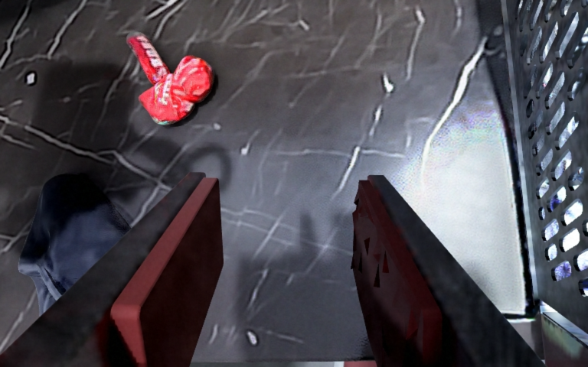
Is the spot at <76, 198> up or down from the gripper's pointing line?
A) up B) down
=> B
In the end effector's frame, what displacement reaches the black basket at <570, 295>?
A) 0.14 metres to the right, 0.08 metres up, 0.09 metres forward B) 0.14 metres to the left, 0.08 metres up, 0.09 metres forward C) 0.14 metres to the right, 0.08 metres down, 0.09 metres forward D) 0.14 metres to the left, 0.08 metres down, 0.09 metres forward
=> C
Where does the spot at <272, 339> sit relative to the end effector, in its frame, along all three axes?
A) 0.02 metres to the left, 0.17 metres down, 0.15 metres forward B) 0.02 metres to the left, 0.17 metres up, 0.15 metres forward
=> A
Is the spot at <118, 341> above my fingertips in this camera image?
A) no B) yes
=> A
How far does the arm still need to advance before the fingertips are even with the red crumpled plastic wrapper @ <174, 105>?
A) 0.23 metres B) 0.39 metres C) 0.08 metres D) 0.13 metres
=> A
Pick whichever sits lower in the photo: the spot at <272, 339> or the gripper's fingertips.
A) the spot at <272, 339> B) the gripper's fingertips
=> A
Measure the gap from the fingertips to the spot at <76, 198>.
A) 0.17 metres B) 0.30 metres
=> B
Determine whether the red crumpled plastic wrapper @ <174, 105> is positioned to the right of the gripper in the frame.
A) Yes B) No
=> B
